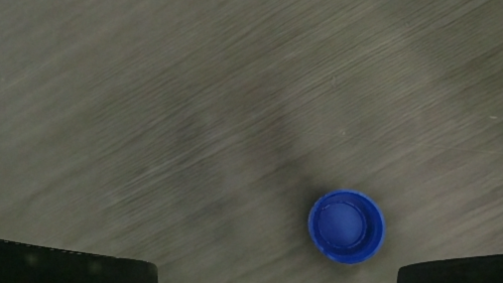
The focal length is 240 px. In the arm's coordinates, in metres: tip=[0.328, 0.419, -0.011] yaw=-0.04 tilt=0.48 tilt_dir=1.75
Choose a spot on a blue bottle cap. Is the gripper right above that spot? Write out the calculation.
Blue bottle cap: at (344, 229)
Where the gripper would land: (278, 243)
Error right in the picture ≈ 0.031 m
Error up in the picture ≈ 0.007 m
Picture right, in the arm's axes = (cos(yaw), sin(yaw)) = (cos(-0.04), sin(-0.04)) = (0.999, -0.040)
Picture up, in the arm's axes = (-sin(yaw), cos(yaw)) = (0.040, 0.999)
Move = error right × picture right + error up × picture up = 0.031 × (0.999, -0.040) + 0.007 × (0.040, 0.999) = (0.031, 0.006) m
Target = tip + move = (0.328, 0.419) + (0.031, 0.006) = (0.359, 0.425) m
Length of the move = √(0.031² + 0.006²) = 0.032 m
Lined up (within 0.02 m)? 0.032 ≥ 0.02, so no
